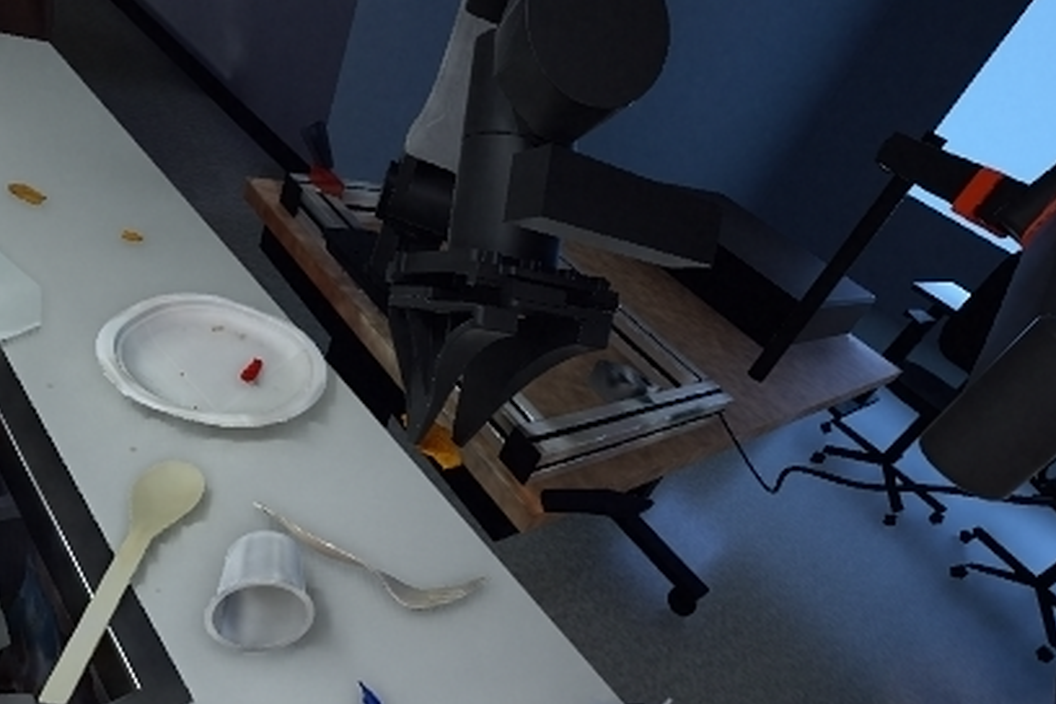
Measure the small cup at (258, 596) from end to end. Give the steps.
Real span ~ 6.1 cm
Opposite edges: (258, 531), (258, 651)
Span in the image = 651 - 531 = 120 px
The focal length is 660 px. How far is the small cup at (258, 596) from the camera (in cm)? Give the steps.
Depth = focal length * real span / span in the image = 660 * 6.1 / 120 = 33.5 cm
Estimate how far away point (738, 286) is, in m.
1.172
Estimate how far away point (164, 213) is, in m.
0.619
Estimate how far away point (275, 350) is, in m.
0.525
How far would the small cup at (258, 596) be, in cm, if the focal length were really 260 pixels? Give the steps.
Depth = focal length * real span / span in the image = 260 * 6.1 / 120 = 13.2 cm
